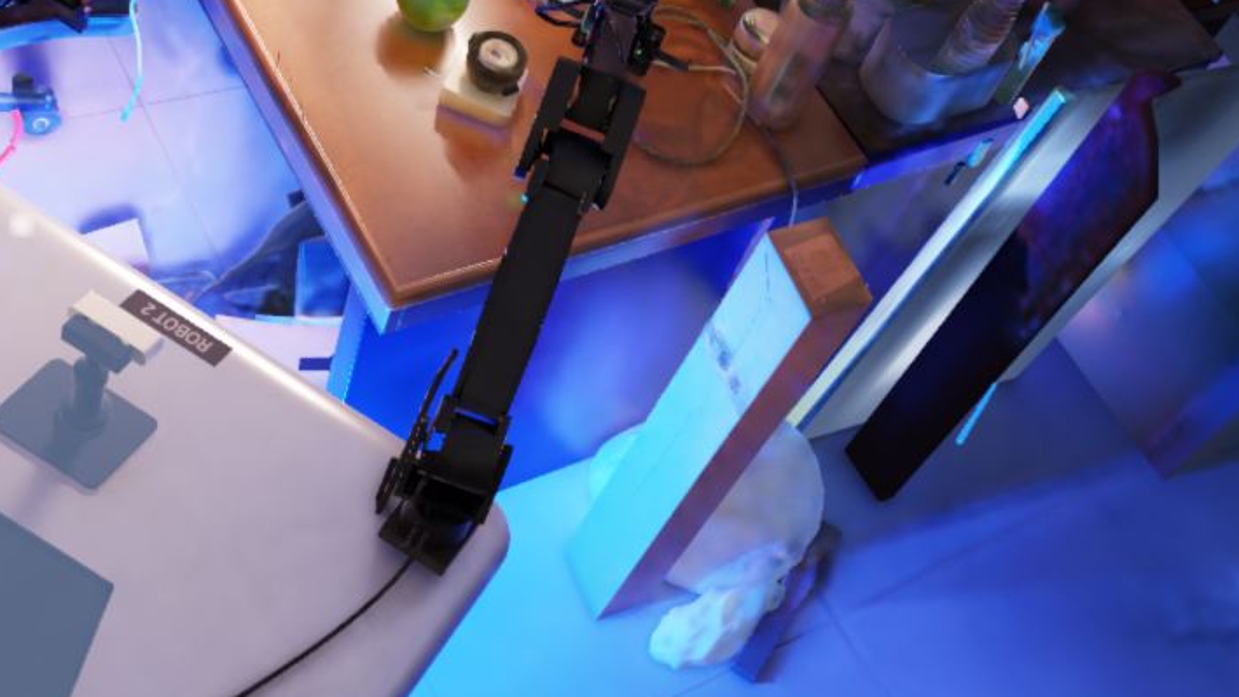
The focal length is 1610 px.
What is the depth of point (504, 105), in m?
1.72
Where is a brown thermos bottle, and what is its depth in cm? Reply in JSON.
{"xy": [815, 27], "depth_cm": 176.9}
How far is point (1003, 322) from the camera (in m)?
2.23
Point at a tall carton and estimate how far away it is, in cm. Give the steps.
Location: (712, 404)
Edge pixels: (668, 386), (758, 453)
Apparent size = sqrt((758 - 668)**2 + (453 - 386)**2) = 112 px
Physical size ~ 13.9 cm
Distance from the camera = focal length * physical size / apparent size = 1610 * 13.9 / 112 = 199.8 cm
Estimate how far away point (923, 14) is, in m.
2.01
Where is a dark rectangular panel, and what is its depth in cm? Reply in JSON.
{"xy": [989, 320], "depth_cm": 224.7}
